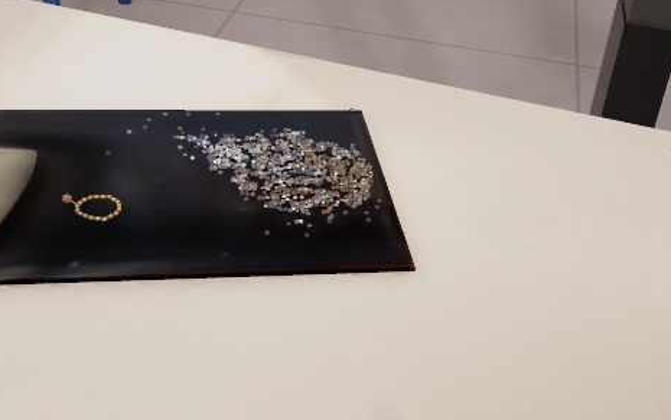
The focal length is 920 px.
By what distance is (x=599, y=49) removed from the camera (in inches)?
82.77

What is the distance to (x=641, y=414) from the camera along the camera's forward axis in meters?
0.266

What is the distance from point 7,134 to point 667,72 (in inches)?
23.76

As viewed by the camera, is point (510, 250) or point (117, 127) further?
point (117, 127)

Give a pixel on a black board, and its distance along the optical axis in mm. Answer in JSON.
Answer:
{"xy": [162, 211], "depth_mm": 330}

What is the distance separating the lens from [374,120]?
0.395 metres

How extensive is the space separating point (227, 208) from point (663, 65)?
572 millimetres

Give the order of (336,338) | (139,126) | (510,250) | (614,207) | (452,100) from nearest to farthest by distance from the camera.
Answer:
(336,338) → (510,250) → (614,207) → (139,126) → (452,100)

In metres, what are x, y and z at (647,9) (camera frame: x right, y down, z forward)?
(0.267, -0.172, 0.762)

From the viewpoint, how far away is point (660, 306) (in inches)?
12.03

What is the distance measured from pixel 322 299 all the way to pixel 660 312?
0.114m

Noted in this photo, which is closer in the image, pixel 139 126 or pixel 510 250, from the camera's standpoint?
pixel 510 250

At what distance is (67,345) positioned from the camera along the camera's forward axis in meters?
0.279

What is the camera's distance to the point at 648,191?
0.363 meters

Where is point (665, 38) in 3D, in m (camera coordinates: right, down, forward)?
(0.286, -0.149, 0.771)

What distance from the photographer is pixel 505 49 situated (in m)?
2.069

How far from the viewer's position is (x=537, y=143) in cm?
38.8
